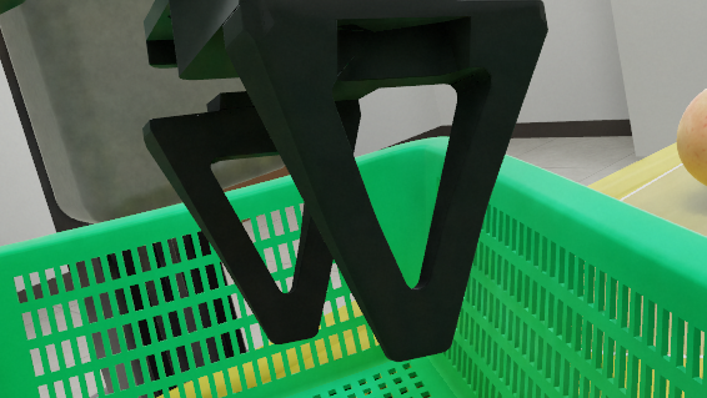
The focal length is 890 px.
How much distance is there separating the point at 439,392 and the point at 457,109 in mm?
230

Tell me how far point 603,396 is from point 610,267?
38 mm

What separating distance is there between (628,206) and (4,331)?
300mm

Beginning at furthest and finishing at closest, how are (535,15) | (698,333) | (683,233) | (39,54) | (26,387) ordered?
(39,54) → (26,387) → (683,233) → (698,333) → (535,15)

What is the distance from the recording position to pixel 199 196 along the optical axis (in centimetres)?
27.3

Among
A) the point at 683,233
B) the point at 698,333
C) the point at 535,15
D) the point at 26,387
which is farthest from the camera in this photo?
the point at 26,387

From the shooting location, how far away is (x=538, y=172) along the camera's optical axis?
331 millimetres

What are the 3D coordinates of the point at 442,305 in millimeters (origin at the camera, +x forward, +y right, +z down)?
(193, 20, 23)

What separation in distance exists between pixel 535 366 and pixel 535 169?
0.250 feet

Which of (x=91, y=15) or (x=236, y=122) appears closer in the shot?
(x=236, y=122)

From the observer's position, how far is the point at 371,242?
0.607 feet

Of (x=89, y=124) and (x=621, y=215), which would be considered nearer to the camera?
(x=621, y=215)

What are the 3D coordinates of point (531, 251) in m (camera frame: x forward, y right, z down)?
(0.311, 0.063, 0.019)

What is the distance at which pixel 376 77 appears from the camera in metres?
0.183

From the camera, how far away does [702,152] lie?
0.553 metres

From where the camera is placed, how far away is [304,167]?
0.583ft

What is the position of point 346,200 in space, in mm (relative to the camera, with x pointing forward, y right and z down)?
(181, -1, 0)

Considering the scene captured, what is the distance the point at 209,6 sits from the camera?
0.203 meters

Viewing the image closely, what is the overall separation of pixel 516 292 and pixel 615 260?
3.18 inches

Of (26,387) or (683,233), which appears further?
(26,387)

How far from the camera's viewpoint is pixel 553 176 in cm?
32.0

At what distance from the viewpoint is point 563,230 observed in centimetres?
28.3

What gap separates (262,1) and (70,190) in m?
0.495
